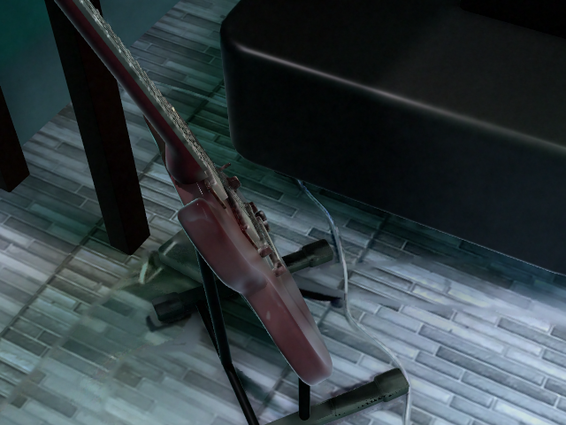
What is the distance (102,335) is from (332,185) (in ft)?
1.335

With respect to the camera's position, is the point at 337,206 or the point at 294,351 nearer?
the point at 294,351

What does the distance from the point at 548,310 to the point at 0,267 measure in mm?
840

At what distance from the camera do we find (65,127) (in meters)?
1.749

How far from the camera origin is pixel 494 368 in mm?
1391

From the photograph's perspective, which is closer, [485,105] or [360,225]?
[485,105]

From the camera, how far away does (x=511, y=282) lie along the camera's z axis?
58.58 inches

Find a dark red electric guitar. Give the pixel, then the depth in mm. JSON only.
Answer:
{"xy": [233, 239], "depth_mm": 1041}

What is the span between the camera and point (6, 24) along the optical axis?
1572 mm

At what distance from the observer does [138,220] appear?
1527mm

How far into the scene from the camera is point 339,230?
1.569 m

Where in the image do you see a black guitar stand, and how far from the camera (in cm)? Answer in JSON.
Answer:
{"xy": [164, 309], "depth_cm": 145.6}

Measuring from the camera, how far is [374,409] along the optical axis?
1.356 metres

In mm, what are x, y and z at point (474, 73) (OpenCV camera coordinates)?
(255, -185, 1318)

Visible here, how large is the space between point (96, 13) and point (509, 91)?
592mm

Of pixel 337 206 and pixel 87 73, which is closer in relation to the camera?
pixel 87 73

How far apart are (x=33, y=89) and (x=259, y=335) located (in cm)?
60.6

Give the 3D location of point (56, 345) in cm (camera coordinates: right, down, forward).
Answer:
(-33.2, 19.5, 144.5)

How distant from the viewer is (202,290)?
58.26 inches
